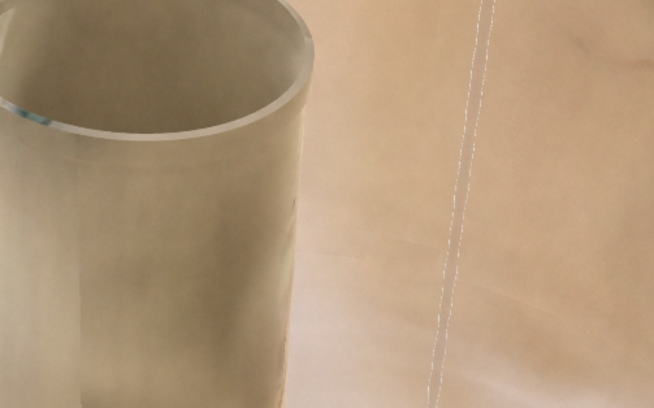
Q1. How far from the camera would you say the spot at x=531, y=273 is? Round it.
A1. approximately 1.5 metres

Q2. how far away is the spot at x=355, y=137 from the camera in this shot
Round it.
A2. approximately 1.5 metres

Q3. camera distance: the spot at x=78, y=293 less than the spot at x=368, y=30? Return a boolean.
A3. true

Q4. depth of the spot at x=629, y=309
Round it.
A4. approximately 1.5 metres

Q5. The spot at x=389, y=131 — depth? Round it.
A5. approximately 1.5 metres

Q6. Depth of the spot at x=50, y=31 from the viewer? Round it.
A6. approximately 1.0 metres

